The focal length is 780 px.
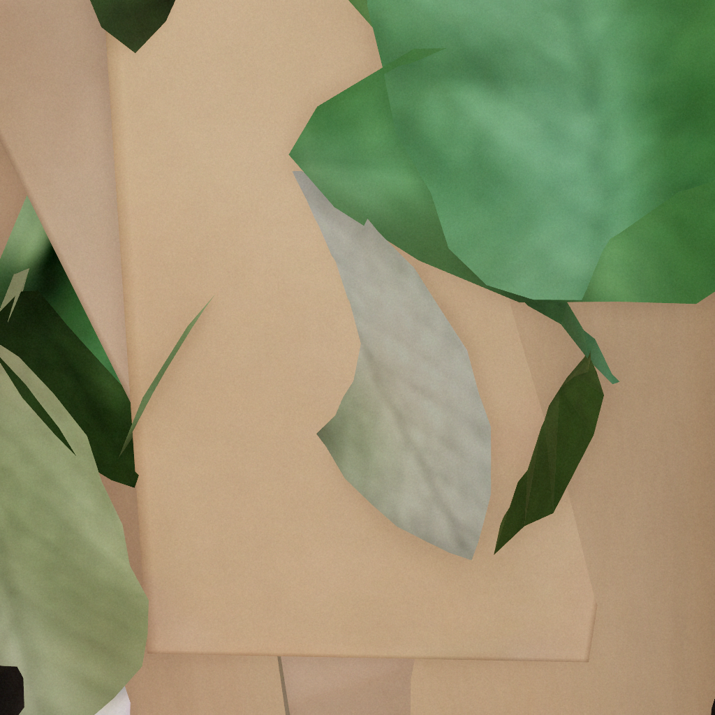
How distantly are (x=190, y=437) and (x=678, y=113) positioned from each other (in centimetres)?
7.5

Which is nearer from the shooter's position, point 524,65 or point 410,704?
point 524,65

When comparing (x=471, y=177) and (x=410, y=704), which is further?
(x=410, y=704)

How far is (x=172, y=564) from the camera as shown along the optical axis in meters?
0.120

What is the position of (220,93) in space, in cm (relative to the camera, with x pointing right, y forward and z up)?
(-1.7, 9.8, 3.3)

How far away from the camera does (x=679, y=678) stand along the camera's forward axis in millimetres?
127

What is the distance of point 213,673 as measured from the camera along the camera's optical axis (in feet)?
0.427

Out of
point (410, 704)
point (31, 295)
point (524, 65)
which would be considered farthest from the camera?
point (410, 704)

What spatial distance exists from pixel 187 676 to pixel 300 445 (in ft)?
0.161

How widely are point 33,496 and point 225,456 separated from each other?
29 mm

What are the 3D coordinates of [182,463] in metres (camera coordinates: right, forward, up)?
(-0.026, 0.114, -0.016)

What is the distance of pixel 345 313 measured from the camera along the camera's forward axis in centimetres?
10.7

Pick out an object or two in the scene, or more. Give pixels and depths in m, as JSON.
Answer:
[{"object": "plant", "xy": [507, 131], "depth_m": 0.089}]

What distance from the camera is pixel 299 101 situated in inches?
3.86

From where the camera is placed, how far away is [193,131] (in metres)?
0.099

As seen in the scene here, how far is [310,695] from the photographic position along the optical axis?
0.131 meters

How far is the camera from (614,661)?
0.415ft

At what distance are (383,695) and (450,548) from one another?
3.5 centimetres
